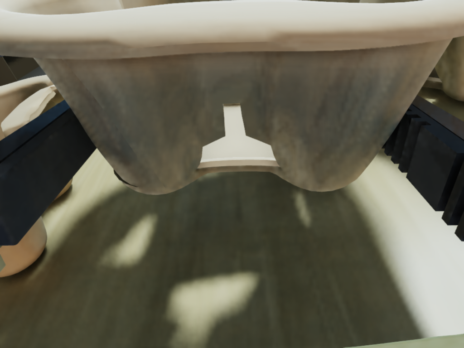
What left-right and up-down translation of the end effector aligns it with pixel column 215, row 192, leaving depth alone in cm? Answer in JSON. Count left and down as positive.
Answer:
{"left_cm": 0.8, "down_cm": 4.0}
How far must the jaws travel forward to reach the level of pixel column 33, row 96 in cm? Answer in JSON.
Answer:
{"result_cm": 2.2}
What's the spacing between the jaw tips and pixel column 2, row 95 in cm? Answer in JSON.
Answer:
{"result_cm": 11.7}
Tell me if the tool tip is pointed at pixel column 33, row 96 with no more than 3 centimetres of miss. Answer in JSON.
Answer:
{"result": false}
